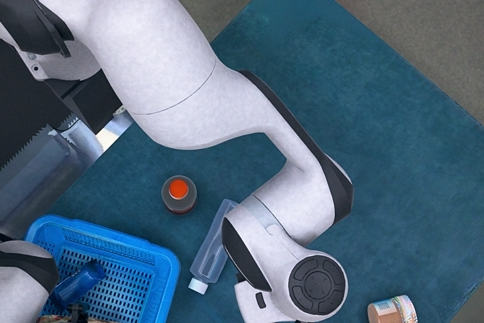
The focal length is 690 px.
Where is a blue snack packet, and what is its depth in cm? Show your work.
Position in the image: (67, 295)
Edges: (53, 304), (100, 266)
Span in the image = sqrt((100 - 53)**2 + (304 - 266)**2) = 60 px
True span ~ 10.7 cm
Distance = focal length * true span / span in the image = 690 * 10.7 / 60 = 123.0 cm
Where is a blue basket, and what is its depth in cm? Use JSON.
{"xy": [165, 260], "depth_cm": 119.8}
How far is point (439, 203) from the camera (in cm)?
134.0
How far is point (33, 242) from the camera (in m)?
1.173
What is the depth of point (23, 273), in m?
0.907
